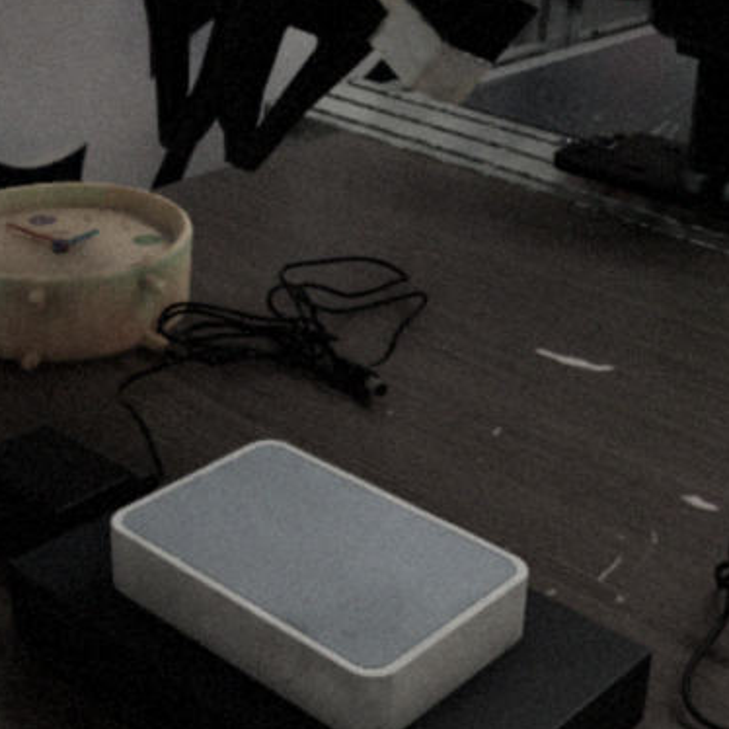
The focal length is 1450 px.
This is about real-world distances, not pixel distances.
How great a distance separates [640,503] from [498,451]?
58mm

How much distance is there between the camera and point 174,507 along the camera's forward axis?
0.42 meters

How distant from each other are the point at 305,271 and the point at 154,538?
0.31 meters

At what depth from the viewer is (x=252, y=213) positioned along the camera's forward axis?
2.493 feet

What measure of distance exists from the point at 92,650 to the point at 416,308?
28.8 cm

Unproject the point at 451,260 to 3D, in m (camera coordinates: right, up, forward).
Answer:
(0.042, 0.051, 0.711)

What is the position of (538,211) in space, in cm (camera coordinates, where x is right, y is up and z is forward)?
(9.3, 8.2, 77.3)

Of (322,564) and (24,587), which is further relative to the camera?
(24,587)

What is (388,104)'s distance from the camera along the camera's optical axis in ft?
3.08

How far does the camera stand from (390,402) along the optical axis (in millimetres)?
581

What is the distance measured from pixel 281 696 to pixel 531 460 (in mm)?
191

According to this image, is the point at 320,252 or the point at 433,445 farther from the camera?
the point at 320,252

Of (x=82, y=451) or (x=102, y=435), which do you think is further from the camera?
(x=102, y=435)

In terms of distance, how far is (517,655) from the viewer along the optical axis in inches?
15.74

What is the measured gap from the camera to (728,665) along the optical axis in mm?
443

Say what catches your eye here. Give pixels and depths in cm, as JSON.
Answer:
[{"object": "beige clock", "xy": [43, 254], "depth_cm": 60.3}, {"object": "black flat box", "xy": [223, 722], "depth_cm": 37.7}, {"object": "white network switch", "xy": [334, 595], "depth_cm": 38.3}]

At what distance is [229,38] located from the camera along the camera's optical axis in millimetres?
513

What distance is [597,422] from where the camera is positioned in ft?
1.88
